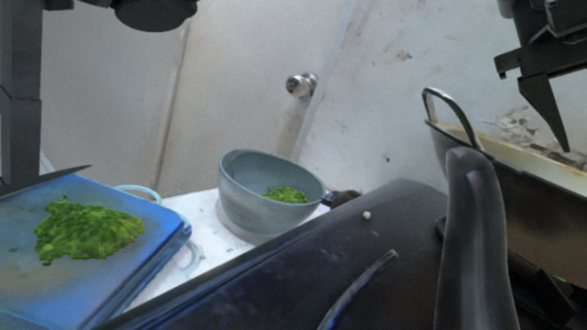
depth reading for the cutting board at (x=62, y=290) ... 225 mm
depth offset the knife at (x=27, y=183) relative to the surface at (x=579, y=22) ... 115 mm
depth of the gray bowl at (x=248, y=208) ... 382 mm
